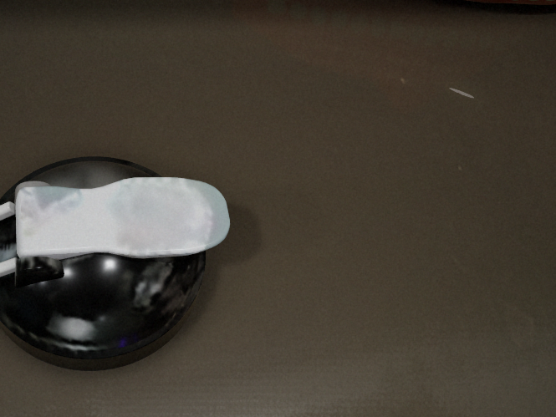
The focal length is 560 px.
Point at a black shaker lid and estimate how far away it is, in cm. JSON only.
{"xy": [102, 283], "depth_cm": 21.4}
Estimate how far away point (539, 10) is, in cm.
40.7
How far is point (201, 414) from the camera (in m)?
0.237
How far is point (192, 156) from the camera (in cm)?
29.3
